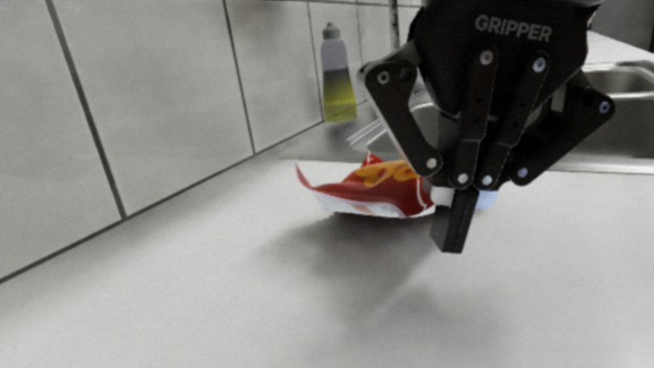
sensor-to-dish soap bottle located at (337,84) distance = 63 centimeters.
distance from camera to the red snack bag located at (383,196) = 23 centimeters.
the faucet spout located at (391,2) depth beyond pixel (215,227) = 42 centimeters.
